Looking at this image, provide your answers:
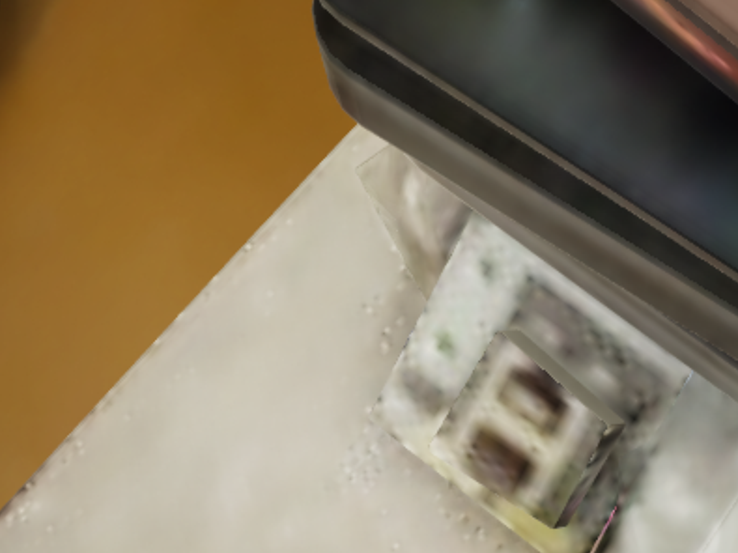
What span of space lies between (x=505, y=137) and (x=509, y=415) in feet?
0.25

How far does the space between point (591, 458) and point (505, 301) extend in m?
0.03

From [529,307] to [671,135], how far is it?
3.44 inches

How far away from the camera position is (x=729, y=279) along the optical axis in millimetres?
422

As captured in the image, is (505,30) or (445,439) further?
(445,439)

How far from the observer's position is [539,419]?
496 millimetres

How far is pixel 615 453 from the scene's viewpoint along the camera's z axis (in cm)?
49.7

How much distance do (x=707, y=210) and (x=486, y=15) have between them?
39 millimetres

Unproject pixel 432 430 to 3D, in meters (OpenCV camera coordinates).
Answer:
(0.010, 0.024, 0.511)

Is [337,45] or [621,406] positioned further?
[621,406]

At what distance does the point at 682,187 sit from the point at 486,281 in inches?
3.61

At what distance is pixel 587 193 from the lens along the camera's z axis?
427mm

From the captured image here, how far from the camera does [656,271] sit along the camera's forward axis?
0.43m

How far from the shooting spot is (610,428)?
0.49 metres

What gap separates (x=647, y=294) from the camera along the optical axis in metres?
0.44

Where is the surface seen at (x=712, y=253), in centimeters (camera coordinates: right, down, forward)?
(4.2, -0.3, 41.1)

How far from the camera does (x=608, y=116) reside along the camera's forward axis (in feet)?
1.37

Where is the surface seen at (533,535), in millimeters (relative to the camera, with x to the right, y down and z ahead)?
(25, 39, 506)

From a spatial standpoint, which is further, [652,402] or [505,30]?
[652,402]

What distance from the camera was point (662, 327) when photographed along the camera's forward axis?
45.9 centimetres

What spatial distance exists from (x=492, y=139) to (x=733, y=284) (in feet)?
0.12
